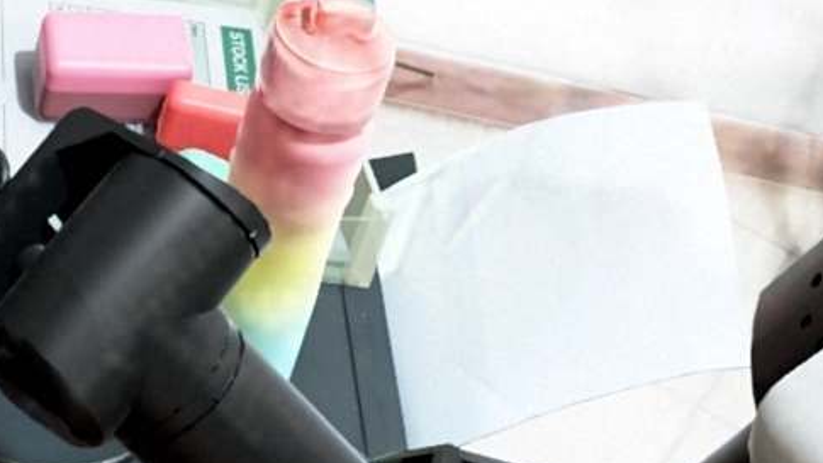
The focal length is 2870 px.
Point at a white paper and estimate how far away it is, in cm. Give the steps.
Pixel: (521, 228)
Edge pixels: (385, 309), (731, 232)
Size in the image = sqrt((731 - 385)^2 + (309 - 232)^2) = 354 px
Physical size ≈ 19.5 cm
Depth = focal length * physical size / size in the image = 2870 * 19.5 / 354 = 158.1 cm
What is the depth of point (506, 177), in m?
1.61
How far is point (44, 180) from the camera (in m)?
1.31
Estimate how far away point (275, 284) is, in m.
1.46
